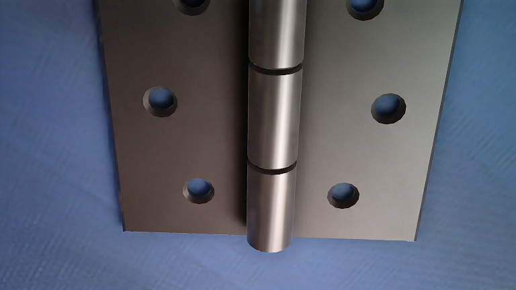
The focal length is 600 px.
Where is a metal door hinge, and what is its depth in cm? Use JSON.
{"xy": [283, 71], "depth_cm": 12.3}
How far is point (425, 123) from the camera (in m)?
0.137
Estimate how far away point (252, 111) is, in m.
0.129
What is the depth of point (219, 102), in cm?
13.6
